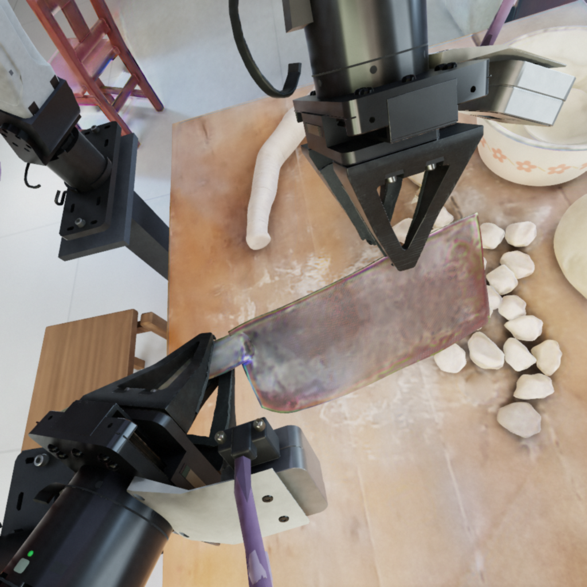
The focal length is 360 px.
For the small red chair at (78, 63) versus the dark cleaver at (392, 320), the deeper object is the small red chair.
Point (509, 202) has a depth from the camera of 403 mm.
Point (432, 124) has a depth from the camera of 152 mm.
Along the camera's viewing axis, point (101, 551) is 148 mm out.
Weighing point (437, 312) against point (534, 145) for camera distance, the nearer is point (437, 312).
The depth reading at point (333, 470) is 335 mm.
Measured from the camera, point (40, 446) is 667 mm away.
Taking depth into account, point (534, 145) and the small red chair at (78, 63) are 1351 mm apart.
